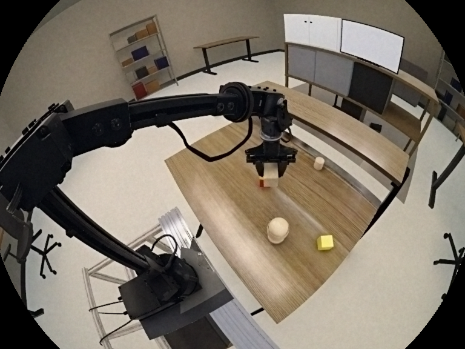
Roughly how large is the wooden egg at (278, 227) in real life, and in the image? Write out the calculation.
Real size ≈ 4.0 cm
Edges: (268, 227), (288, 227)
Apparent size = 288 - 268 = 20 px
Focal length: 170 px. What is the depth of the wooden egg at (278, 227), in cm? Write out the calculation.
Depth = focal length × real size / apparent size = 170 × 4.0 / 20 = 34.0 cm
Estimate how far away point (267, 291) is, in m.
0.302
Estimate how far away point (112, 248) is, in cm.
13.9
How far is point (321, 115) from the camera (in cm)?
44.9
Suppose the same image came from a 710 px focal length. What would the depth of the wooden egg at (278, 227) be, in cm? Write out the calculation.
Depth = focal length × real size / apparent size = 710 × 4.0 / 20 = 142.0 cm
